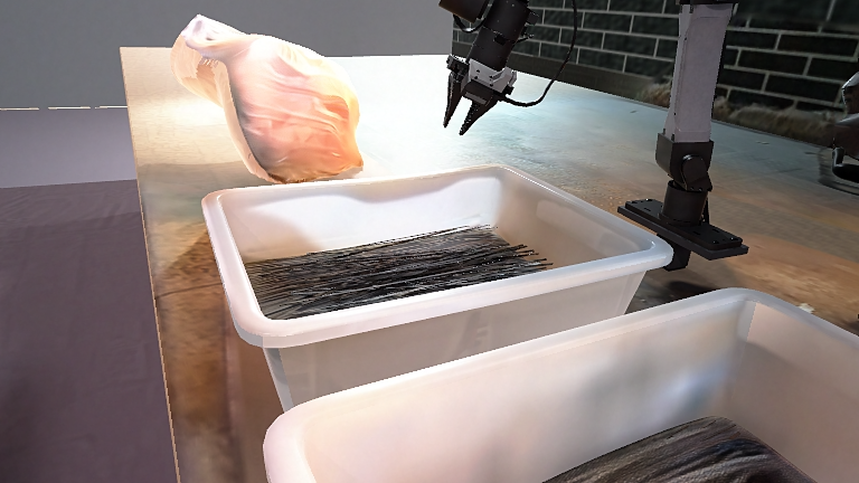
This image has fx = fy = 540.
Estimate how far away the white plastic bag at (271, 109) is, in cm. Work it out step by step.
Physical size ≈ 37.7 cm
Edges: (175, 77), (355, 137)
Size in pixels = sqrt((355 - 175)^2 + (137 - 77)^2) = 190 px
Depth = focal length * physical size / size in pixels = 540 * 37.7 / 190 = 107.1 cm
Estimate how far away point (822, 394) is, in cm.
40.1
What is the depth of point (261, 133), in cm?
100.3
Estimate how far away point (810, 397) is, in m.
0.41
